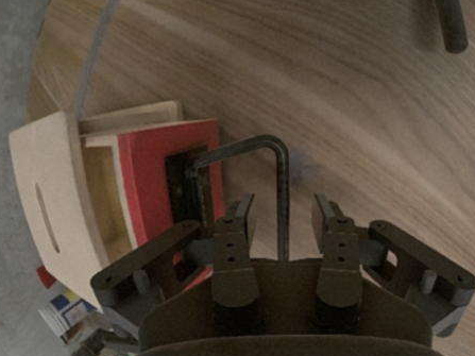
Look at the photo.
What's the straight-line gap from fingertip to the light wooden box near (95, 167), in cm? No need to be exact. 18
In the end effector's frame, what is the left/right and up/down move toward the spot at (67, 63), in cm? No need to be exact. left by 29, then up by 15
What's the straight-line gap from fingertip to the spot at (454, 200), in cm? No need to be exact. 13
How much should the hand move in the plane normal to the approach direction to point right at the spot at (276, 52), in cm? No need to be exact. left by 1, then up by 10
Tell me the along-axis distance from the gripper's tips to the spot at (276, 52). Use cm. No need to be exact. 4
